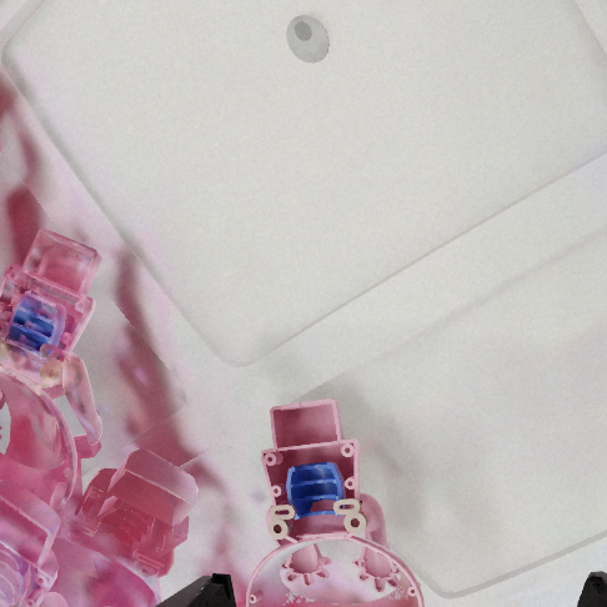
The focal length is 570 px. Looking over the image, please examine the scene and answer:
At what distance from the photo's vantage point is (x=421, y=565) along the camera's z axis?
212 millimetres

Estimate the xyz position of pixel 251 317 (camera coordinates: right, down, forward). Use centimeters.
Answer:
(-1.6, 0.4, 18.0)

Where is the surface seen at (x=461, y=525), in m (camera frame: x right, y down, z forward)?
(0.059, 0.085, 0.200)

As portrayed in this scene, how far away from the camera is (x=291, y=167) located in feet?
0.52

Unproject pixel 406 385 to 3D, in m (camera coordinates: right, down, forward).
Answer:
(0.033, 0.026, 0.180)

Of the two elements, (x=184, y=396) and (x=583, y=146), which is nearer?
(x=583, y=146)

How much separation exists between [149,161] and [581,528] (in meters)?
0.20

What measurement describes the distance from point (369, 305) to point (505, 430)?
0.215 ft

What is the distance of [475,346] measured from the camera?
0.557 feet

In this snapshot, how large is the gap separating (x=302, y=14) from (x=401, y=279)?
81mm

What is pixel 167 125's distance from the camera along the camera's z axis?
0.528 ft

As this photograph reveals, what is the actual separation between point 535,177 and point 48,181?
0.492ft

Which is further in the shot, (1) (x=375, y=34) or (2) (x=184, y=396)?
(2) (x=184, y=396)

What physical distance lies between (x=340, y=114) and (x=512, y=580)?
7.51 inches

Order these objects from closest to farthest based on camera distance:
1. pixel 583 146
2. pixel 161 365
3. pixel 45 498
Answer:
pixel 583 146, pixel 45 498, pixel 161 365

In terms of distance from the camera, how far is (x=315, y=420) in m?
0.19

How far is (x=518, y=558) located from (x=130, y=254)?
18.8 centimetres

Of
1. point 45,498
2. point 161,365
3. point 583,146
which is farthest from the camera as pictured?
point 161,365

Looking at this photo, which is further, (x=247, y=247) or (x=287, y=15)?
(x=247, y=247)

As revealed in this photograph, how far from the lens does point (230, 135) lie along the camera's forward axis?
159 mm

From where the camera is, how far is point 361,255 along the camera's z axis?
6.51 inches

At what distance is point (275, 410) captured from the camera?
0.18m

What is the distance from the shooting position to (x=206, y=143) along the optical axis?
161mm
